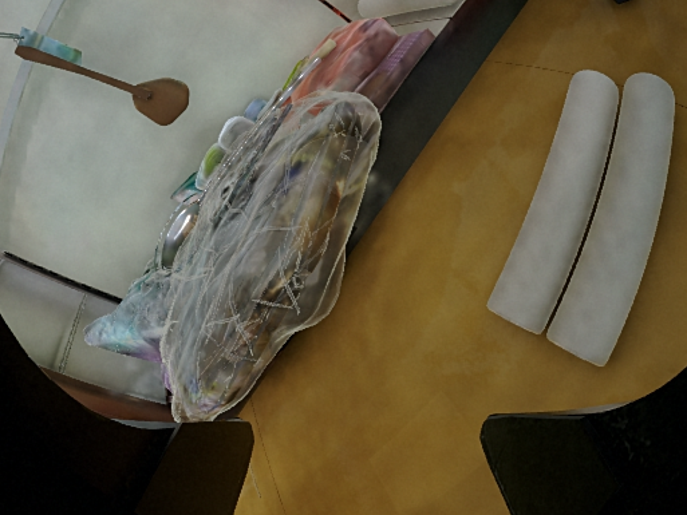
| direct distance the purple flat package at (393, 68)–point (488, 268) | 313mm |
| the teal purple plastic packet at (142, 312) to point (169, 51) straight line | 531mm |
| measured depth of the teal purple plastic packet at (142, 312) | 543mm |
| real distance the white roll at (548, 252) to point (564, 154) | 100mm |
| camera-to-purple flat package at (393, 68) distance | 433mm |
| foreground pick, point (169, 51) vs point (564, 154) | Point (564, 154) |
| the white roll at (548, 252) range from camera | 252mm |
